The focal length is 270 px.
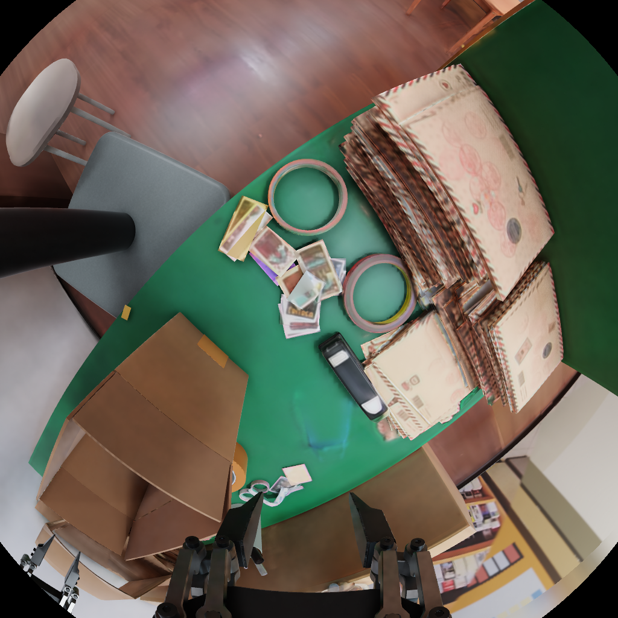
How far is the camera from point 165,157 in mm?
642

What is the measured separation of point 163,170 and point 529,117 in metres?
0.858

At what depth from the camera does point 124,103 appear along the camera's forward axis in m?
0.740

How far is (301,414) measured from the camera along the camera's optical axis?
0.364 meters

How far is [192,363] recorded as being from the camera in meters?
0.253

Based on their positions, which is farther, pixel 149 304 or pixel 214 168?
pixel 214 168

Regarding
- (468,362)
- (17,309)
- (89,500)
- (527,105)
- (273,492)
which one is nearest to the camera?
(527,105)

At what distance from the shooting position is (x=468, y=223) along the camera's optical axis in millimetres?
184

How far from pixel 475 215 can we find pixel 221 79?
3.848 ft

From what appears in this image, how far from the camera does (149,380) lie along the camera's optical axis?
18.4 cm

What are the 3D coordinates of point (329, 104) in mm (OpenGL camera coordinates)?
(82, 825, -856)

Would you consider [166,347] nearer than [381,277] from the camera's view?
Yes

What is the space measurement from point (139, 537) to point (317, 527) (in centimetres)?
34.8

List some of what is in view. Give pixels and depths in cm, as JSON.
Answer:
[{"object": "thin tape ring", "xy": [348, 308], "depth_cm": 30.9}, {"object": "black stapler", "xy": [357, 387], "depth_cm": 30.7}, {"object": "stool", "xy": [104, 123], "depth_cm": 60.8}, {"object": "brown cardboard box", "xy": [175, 414], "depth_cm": 18.1}]

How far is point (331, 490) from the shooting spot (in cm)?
42.4

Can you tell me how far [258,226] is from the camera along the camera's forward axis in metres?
0.279

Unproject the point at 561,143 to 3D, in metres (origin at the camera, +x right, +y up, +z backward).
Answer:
(0.221, 0.144, -0.124)

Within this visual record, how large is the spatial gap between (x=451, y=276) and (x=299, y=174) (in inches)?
7.85
